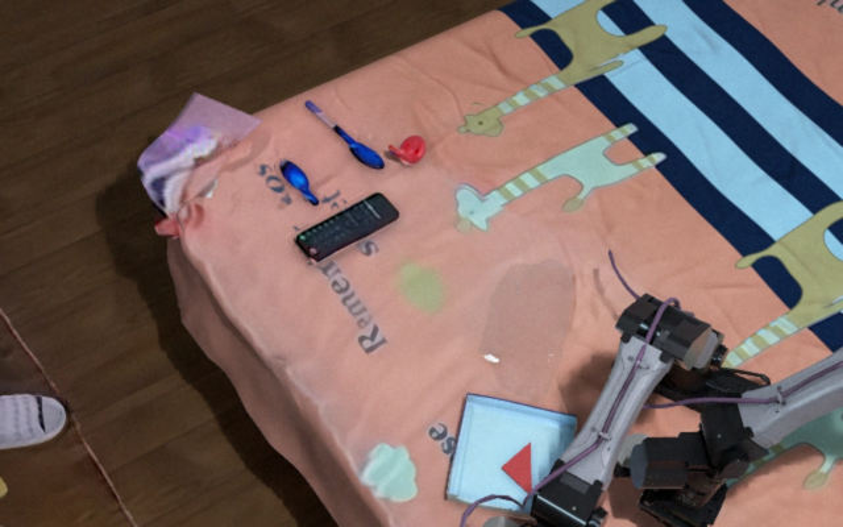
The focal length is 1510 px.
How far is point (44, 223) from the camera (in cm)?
298.2
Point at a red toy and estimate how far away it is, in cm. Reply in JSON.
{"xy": [411, 156], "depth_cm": 245.8}
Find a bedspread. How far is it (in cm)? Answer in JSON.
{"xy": [426, 279], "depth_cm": 235.1}
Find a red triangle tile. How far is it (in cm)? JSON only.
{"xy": [522, 472], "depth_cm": 214.5}
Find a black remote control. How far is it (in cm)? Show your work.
Position in the image: (340, 232)
Endpoints: (303, 251), (391, 204)
Apparent size = √((391 − 303)² + (251 − 204)²) = 100 px
True size ≈ 16.6 cm
Distance = focal length × true size / apparent size = 1510 × 16.6 / 100 = 250.7 cm
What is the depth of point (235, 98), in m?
3.209
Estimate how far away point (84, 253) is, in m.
2.939
